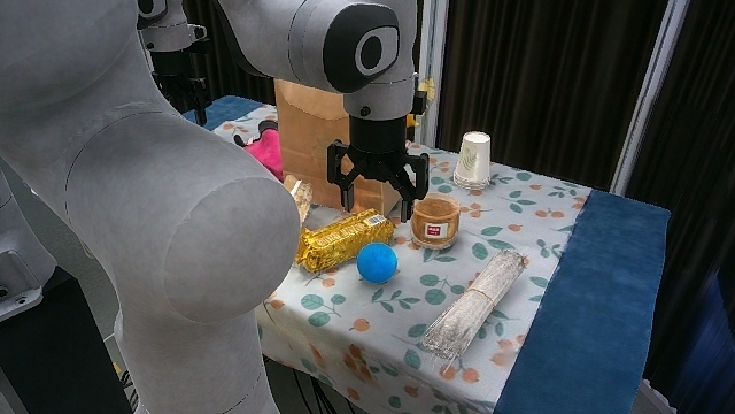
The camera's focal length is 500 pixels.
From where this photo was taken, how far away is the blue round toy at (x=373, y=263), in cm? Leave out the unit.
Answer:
74.7
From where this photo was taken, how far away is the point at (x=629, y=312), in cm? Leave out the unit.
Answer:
72.7
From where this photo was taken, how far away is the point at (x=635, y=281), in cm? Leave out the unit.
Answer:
78.3
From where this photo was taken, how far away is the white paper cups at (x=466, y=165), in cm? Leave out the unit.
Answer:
100.0
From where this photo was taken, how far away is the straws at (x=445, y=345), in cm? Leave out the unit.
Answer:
61.9
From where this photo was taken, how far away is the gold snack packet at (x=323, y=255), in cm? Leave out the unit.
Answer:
79.2
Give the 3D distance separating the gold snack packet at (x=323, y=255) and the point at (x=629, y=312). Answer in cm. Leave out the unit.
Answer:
46.2
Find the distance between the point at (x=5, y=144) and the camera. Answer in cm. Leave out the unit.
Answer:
29.4
